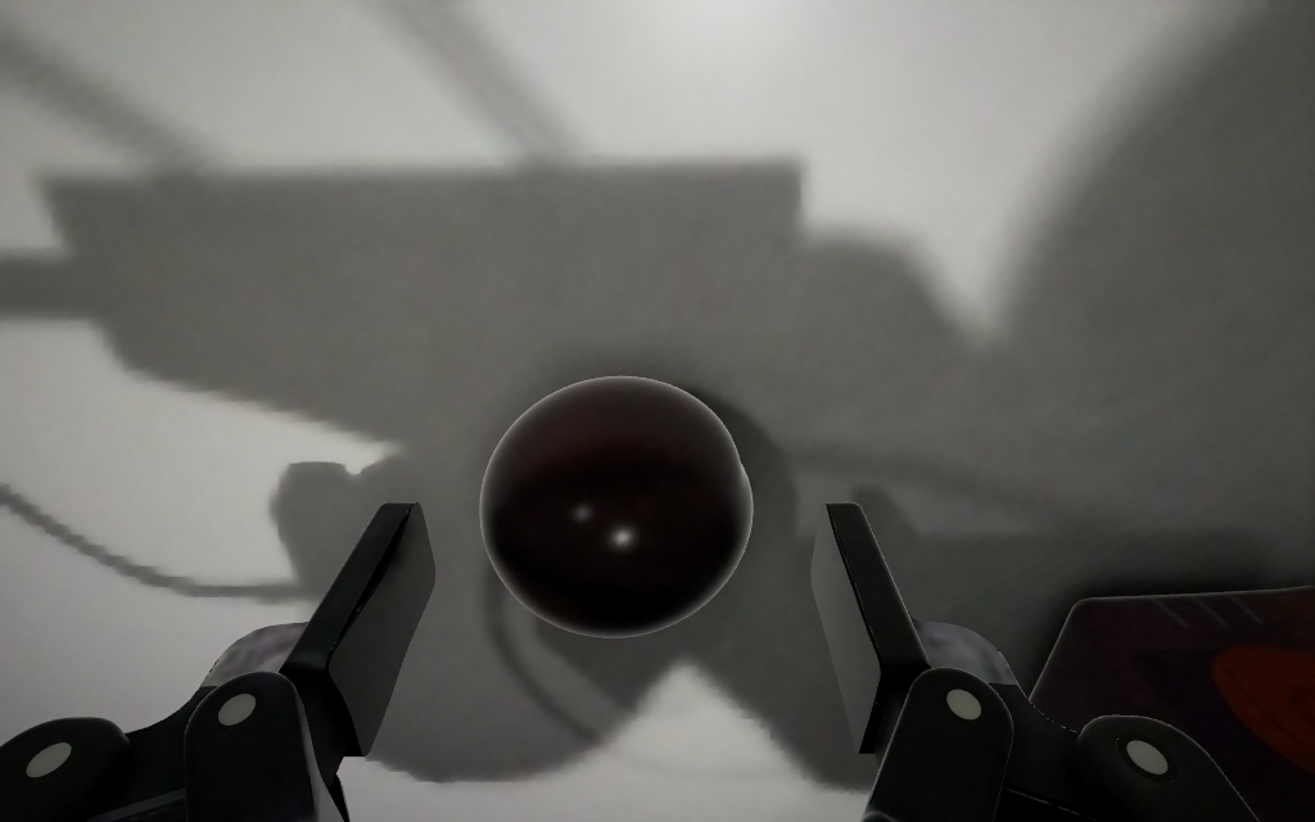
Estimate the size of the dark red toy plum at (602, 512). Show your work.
Actual size ≈ 4.9 cm
Edges: (489, 558), (739, 457)
Size in the image = sqrt((739 - 489)^2 + (558 - 457)^2) = 270 px
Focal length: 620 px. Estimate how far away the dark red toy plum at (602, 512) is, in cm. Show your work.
Depth = focal length * actual size / size in the image = 620 * 4.9 / 270 = 11.3 cm
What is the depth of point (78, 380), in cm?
14.0
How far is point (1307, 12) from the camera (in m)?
0.106
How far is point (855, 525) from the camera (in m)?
0.108
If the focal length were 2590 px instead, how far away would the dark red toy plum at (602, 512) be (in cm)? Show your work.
Depth = focal length * actual size / size in the image = 2590 * 4.9 / 270 = 47.0 cm
